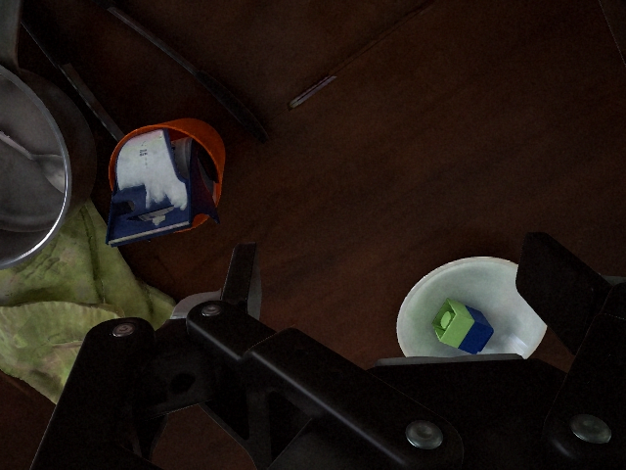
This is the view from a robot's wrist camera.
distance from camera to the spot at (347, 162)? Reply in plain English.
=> I'd say 41.9 cm.
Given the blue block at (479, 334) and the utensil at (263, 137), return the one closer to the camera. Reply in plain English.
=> Closer: the utensil
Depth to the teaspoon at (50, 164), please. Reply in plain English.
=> I'd say 40.2 cm.
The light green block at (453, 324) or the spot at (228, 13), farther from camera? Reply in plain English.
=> The light green block at (453, 324) is the farther one.
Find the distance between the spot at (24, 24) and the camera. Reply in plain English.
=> Around 35.5 cm.
